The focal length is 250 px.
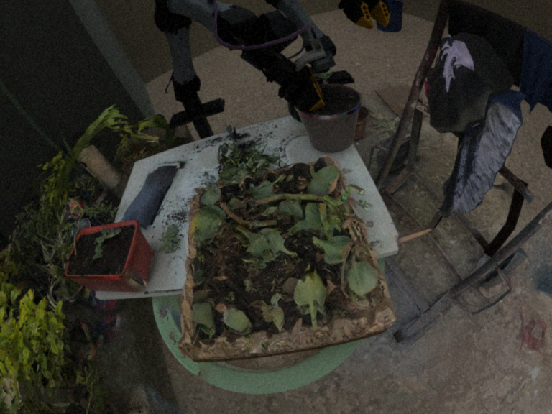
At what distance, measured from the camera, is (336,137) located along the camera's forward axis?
1.711 feet

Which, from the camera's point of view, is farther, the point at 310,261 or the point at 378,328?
the point at 310,261

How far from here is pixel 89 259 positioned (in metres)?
0.410

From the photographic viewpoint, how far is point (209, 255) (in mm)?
389

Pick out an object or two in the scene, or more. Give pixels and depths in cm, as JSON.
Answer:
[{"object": "cardboard egg trays", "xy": [259, 253], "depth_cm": 35.8}]

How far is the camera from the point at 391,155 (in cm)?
67.7

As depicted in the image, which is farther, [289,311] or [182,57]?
[182,57]

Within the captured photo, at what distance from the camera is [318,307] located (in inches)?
11.87

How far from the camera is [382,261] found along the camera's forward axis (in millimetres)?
418

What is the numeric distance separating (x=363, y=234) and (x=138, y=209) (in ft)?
1.759

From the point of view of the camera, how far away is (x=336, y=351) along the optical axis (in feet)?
1.123

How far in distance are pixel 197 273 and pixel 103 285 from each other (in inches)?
9.53

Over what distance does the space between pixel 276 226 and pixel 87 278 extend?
0.385 metres

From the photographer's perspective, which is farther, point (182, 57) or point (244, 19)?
point (182, 57)

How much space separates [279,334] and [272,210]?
7.70 inches

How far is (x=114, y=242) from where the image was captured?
422 mm

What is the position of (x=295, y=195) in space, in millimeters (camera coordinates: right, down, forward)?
(31, -19, 400)

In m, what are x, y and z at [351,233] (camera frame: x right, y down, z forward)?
(0.111, 0.039, 0.360)
